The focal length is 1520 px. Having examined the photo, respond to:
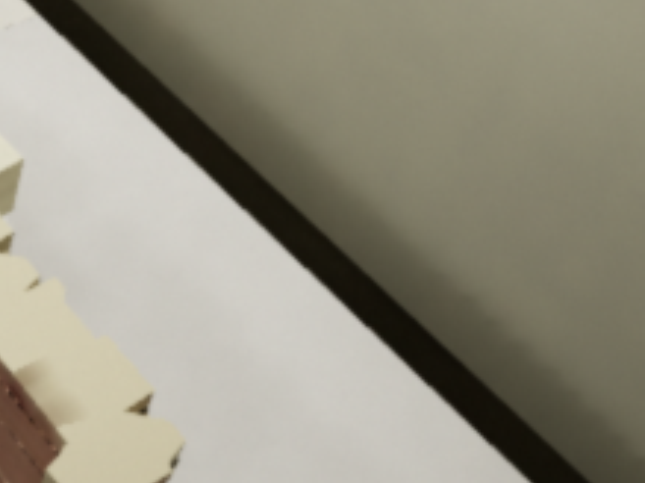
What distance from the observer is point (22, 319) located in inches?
78.57

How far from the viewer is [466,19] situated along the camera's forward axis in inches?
130.51

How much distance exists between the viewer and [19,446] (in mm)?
1997

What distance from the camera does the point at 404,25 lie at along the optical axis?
3.441 metres

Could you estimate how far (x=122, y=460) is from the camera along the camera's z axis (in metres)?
1.906

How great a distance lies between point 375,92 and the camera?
11.811 feet

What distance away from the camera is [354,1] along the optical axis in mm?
3511
